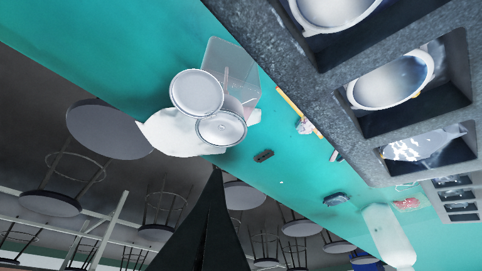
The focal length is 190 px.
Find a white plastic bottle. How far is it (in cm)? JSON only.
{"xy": [383, 229], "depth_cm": 47.6}
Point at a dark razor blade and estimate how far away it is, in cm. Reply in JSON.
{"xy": [265, 152], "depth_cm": 36.1}
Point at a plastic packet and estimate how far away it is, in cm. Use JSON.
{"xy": [423, 201], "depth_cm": 49.5}
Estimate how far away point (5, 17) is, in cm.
20.4
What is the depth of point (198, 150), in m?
0.351
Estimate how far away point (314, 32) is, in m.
0.119
